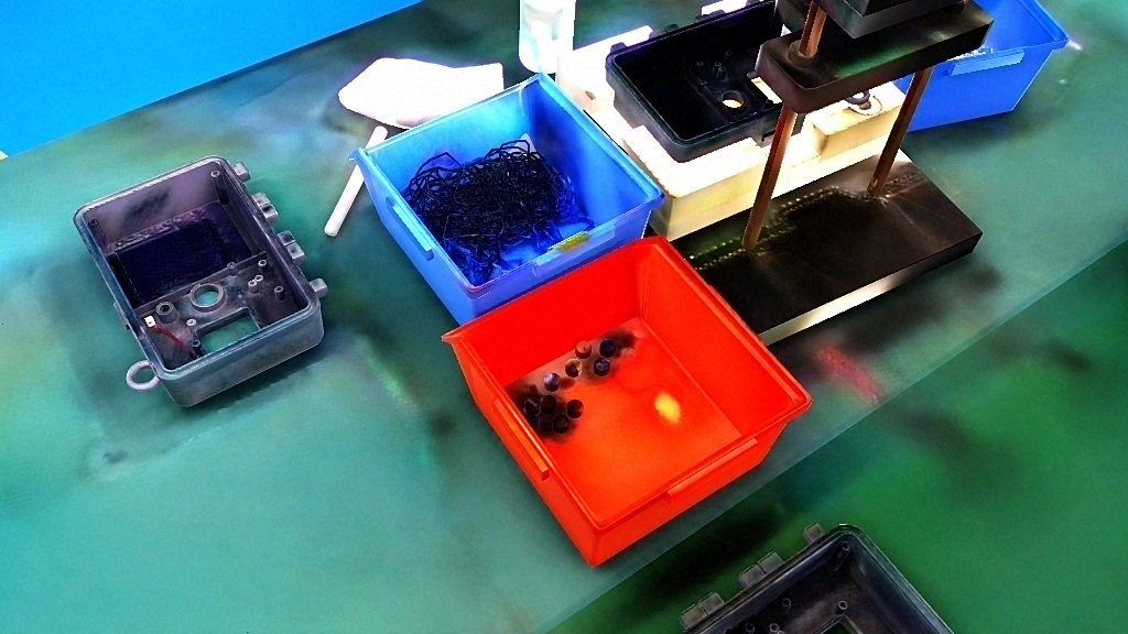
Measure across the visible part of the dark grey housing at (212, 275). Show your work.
Physical span ≈ 10.0 cm
Edge pixels: (118, 312), (296, 243)
Span in the image = √((296 − 118)² + (312 − 243)²) = 191 px
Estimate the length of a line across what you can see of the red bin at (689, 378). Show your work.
Physical span ≈ 13.4 cm
Edge pixels: (512, 455), (737, 313)
Span in the image = √((737 − 512)² + (455 − 313)²) = 266 px
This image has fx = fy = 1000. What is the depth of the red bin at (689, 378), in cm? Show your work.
Depth = focal length × physical span ÷ span in the image = 1000 × 13.4 ÷ 266 = 50.4 cm
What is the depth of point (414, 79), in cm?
66.6
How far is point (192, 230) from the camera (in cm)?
60.0
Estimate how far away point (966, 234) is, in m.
0.604
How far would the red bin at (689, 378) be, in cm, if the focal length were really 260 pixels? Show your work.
Depth = focal length × physical span ÷ span in the image = 260 × 13.4 ÷ 266 = 13.1 cm
